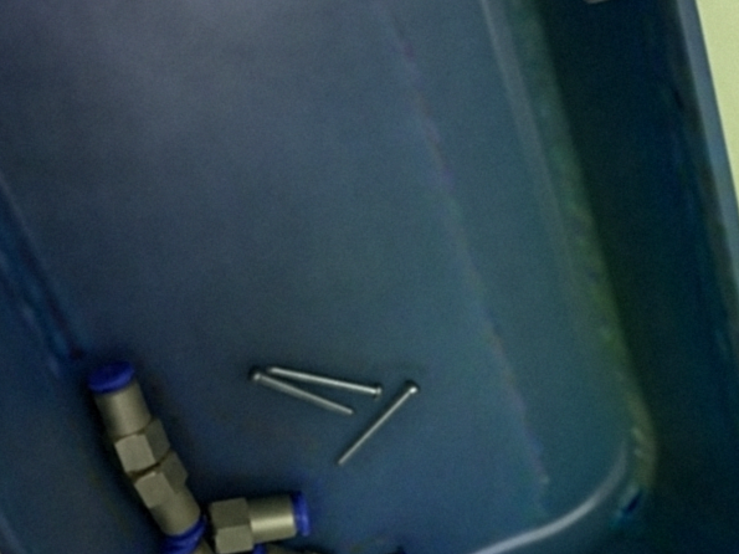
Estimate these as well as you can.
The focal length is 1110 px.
Please report the distance between the lens and the pipe connector at (x=124, y=426). Measure in metres.
0.286

Camera-to-pixel (x=467, y=229) range, in metres?
0.299

Along the viewing direction, how far away is pixel (x=512, y=434), in metres?
0.325

